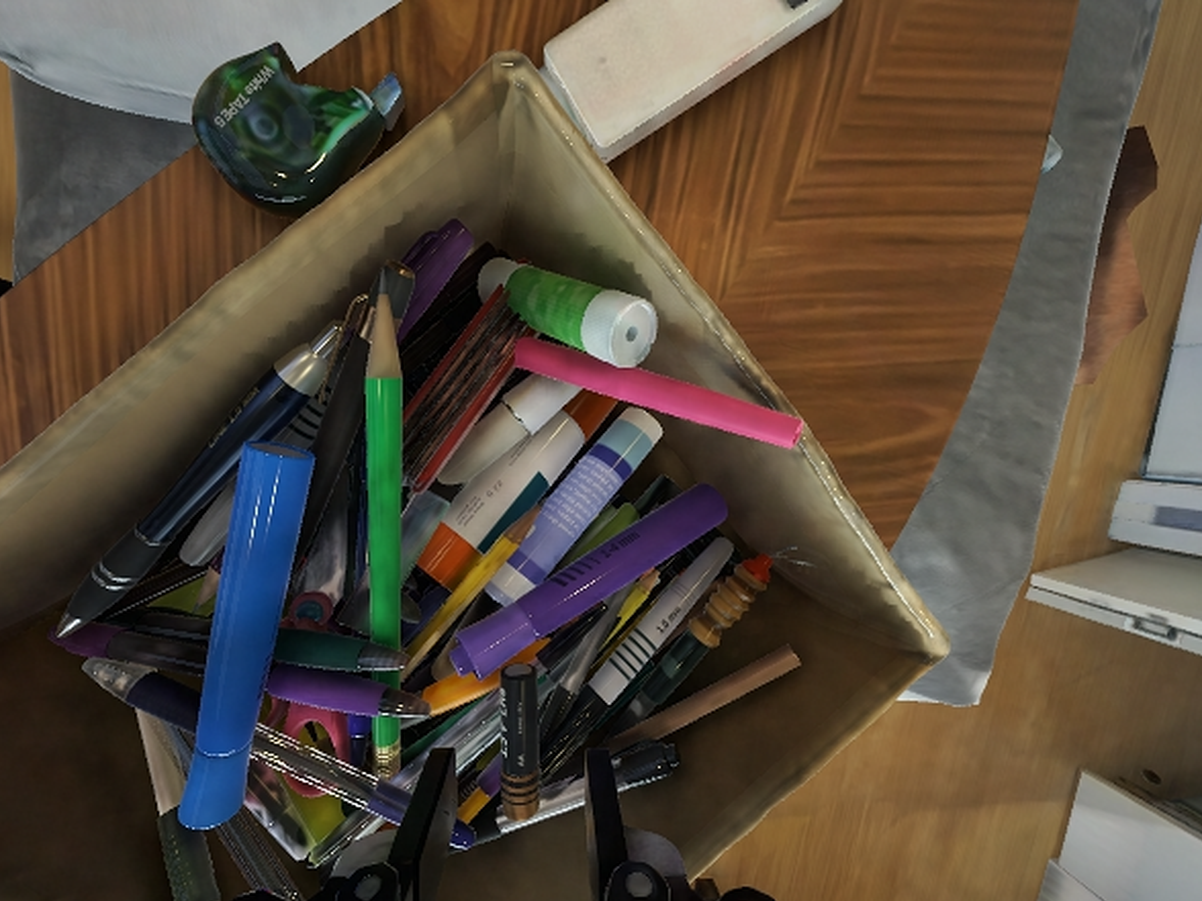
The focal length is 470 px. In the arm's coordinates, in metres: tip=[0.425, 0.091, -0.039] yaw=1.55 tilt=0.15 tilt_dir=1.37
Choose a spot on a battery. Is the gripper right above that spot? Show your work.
Battery: at (520, 777)
Going straight down, the gripper lands at: (516, 730)
Error right in the image ~ 0.000 m
Error up in the image ~ -0.016 m
Image right, in the arm's axes = (cos(yaw), sin(yaw)) = (cos(1.55), sin(1.55)) = (0.021, 1.000)
Image up, in the arm's axes = (-sin(yaw), cos(yaw)) = (-1.000, 0.021)
Move = error right * image right + error up * image up = 0.000 * (0.021, 1.000) + (-0.016) * (-1.000, 0.021) = (0.016, 0.000) m
New position = tip + move = (0.425, 0.091) + (0.016, 0.000) = (0.441, 0.091) m
Length of the move = sqrt(0.016**2 + 0.000**2) = 0.016 m
Lined up (within 0.02 m)? 0.016 < 0.02, so yes
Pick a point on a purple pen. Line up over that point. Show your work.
Purple pen: at (313, 693)
Going straight down, the gripper lands at: (516, 730)
Error right in the image ~ -0.064 m
Error up in the image ~ 0.017 m
Image right, in the arm's axes = (cos(yaw), sin(yaw)) = (cos(1.55), sin(1.55)) = (0.021, 1.000)
Image up, in the arm's axes = (-sin(yaw), cos(yaw)) = (-1.000, 0.021)
Move = error right * image right + error up * image up = -0.064 * (0.021, 1.000) + 0.017 * (-1.000, 0.021) = (-0.018, -0.064) m
New position = tip + move = (0.425, 0.091) + (-0.018, -0.064) = (0.407, 0.027) m
Length of the move = sqrt((-0.018)**2 + (-0.064)**2) = 0.066 m
Already lined up (within 0.02 m)? 0.066 >= 0.02, so no
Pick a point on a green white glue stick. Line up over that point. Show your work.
Green white glue stick: at (538, 305)
Going straight down, the gripper lands at: (516, 730)
Error right in the image ~ 0.009 m
Error up in the image ~ 0.138 m
Image right, in the arm's axes = (cos(yaw), sin(yaw)) = (cos(1.55), sin(1.55)) = (0.021, 1.000)
Image up, in the arm's axes = (-sin(yaw), cos(yaw)) = (-1.000, 0.021)
Move = error right * image right + error up * image up = 0.009 * (0.021, 1.000) + 0.138 * (-1.000, 0.021) = (-0.138, 0.012) m
New position = tip + move = (0.425, 0.091) + (-0.138, 0.012) = (0.287, 0.103) m
Length of the move = sqrt((-0.138)**2 + 0.012**2) = 0.139 m
Already lined up (within 0.02 m)? 0.139 >= 0.02, so no
